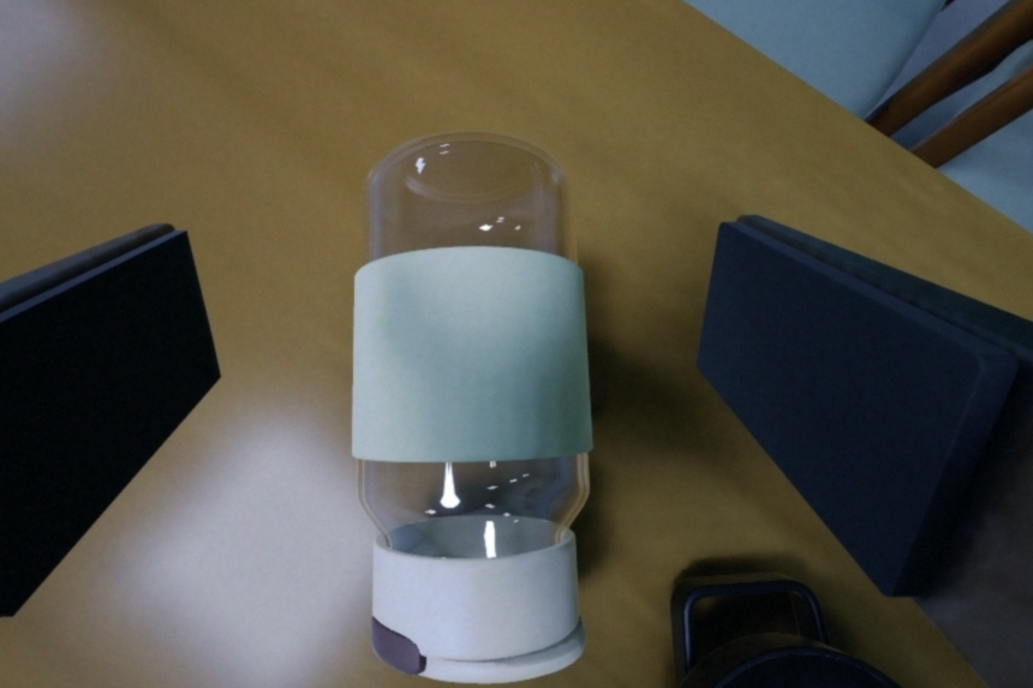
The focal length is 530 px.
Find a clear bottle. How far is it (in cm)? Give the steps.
Pixel: (446, 353)
Edge pixels: (472, 129), (472, 558)
Apparent size = 558 - 129 = 429 px
Actual size: about 12.3 cm
Distance from the camera = focal length * actual size / apparent size = 530 * 12.3 / 429 = 15.2 cm
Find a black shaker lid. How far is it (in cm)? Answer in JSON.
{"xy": [787, 668], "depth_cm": 18.7}
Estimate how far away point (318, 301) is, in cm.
23.2
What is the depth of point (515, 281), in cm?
15.4
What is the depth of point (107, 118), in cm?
24.6
